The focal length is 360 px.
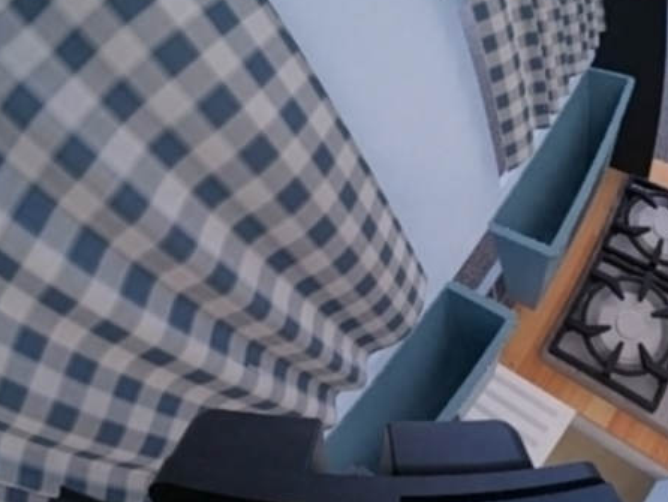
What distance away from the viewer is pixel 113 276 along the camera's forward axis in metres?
0.08

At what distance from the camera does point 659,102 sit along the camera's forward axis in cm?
27.2

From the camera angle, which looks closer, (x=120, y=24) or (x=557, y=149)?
(x=120, y=24)

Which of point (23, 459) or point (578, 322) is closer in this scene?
point (23, 459)

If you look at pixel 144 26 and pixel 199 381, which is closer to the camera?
pixel 144 26

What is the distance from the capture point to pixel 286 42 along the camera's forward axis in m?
0.09

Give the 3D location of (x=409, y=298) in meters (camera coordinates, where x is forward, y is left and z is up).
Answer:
(0.173, -0.037, -0.023)

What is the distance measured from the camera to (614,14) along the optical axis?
242mm

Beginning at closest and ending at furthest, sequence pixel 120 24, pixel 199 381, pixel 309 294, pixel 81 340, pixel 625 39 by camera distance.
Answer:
pixel 120 24
pixel 81 340
pixel 199 381
pixel 309 294
pixel 625 39

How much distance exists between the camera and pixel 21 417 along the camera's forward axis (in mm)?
68

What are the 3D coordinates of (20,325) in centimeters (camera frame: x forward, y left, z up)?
(7.0, 8.4, -1.7)

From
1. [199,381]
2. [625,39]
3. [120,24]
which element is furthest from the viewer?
[625,39]

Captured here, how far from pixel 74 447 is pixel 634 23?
514mm

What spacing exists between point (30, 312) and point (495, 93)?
0.708ft

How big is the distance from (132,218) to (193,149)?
2.3cm

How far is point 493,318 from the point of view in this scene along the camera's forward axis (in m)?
0.21

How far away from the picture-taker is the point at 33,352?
73mm

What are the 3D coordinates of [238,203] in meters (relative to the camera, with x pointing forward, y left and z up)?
(0.103, 0.028, 0.014)

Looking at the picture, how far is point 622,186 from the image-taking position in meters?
0.37

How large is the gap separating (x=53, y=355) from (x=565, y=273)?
44.8 cm

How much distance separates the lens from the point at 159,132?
0.08 metres

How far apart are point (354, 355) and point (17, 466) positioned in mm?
152

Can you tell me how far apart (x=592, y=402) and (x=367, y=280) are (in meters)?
0.30
